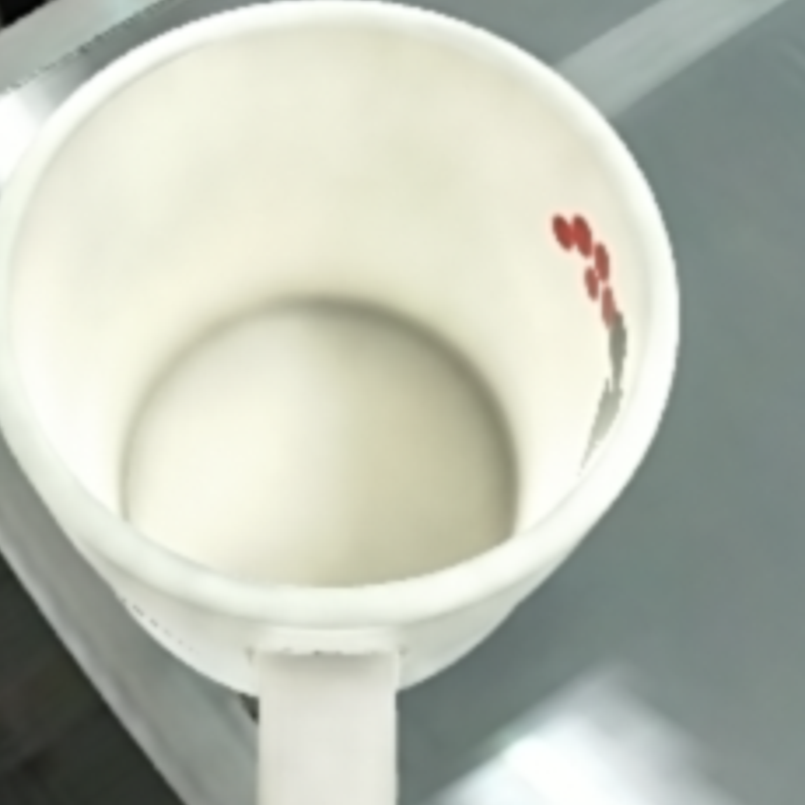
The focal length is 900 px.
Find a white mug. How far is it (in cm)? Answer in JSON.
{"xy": [260, 334], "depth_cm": 21.1}
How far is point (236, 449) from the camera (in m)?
0.202
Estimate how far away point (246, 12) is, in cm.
11.8
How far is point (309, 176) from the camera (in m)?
0.161
